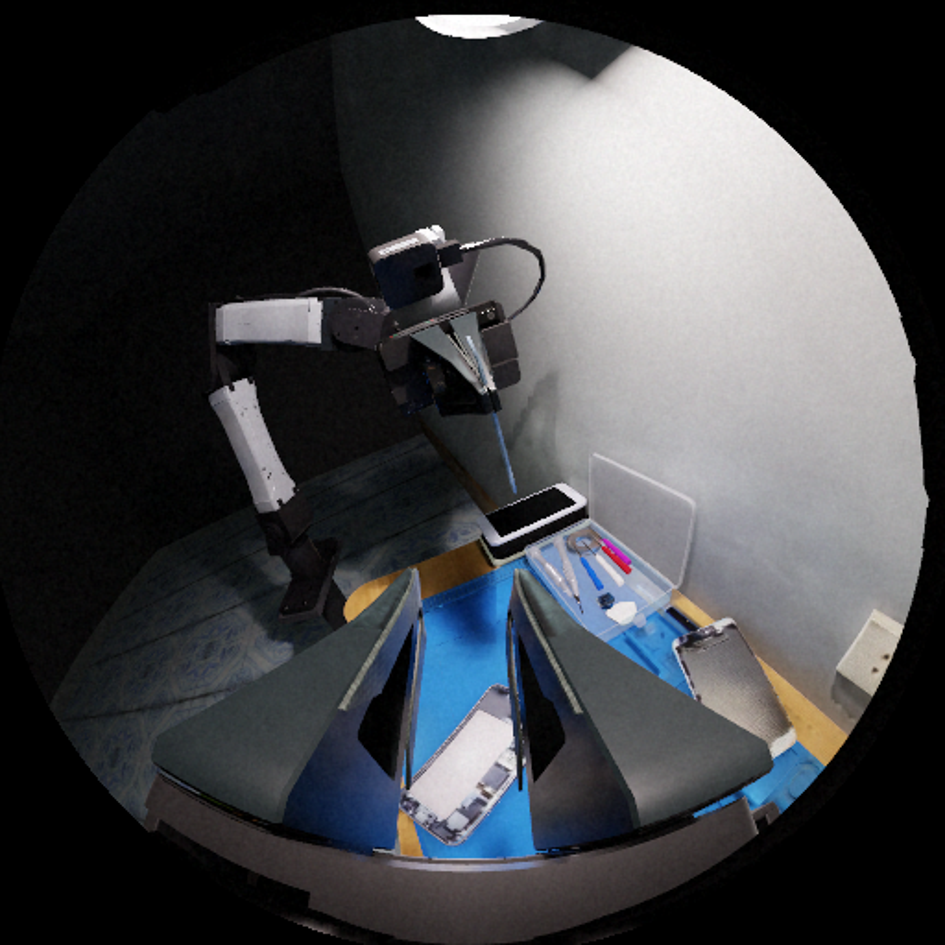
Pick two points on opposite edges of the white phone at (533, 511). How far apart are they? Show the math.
Physical span ≈ 15.0 cm
Edges: (483, 533), (578, 492)
Span in pixels = √((578 - 483)² + (533 - 492)²) = 103 px
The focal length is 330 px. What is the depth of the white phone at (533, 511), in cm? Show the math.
Distance = focal length · physical span / span in pixels = 330 · 15.0 / 103 = 48.1 cm
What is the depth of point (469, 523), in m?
1.380
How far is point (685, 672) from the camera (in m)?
0.211
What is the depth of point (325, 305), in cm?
28.5
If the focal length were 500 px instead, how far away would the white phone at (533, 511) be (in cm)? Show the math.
Distance = focal length · physical span / span in pixels = 500 · 15.0 / 103 = 72.8 cm
